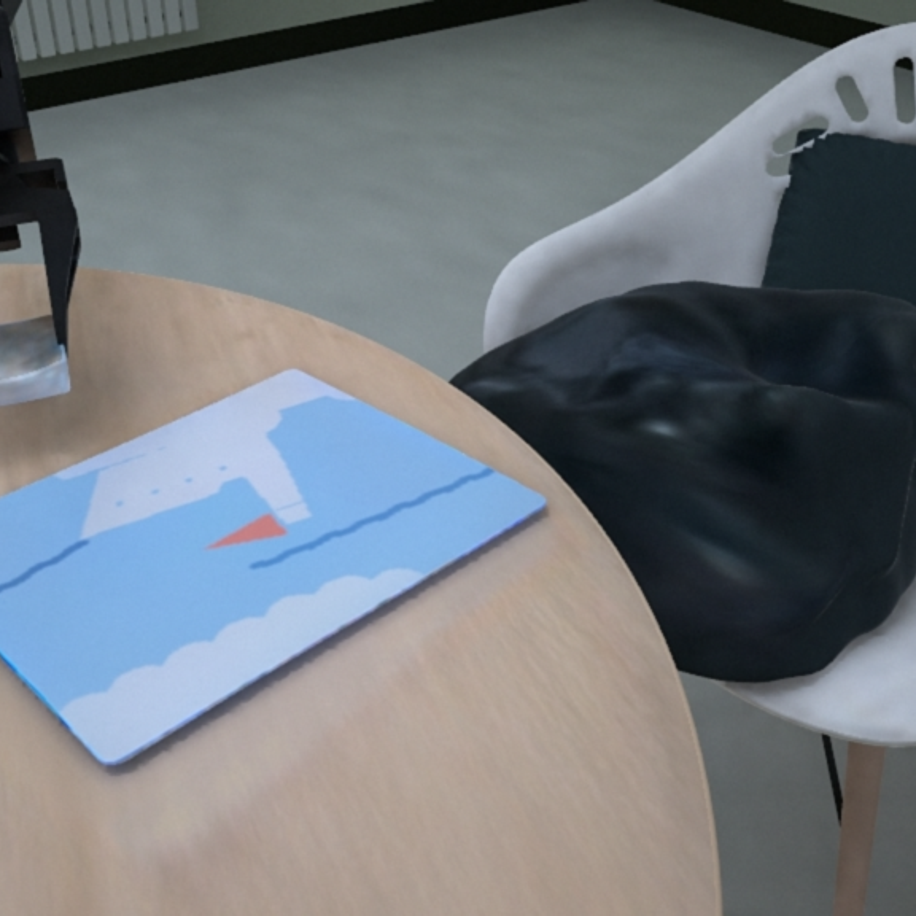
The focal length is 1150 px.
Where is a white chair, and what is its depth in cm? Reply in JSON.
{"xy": [622, 240], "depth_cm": 119.5}
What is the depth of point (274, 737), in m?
0.469
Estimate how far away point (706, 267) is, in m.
1.246
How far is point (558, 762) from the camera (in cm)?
45.1
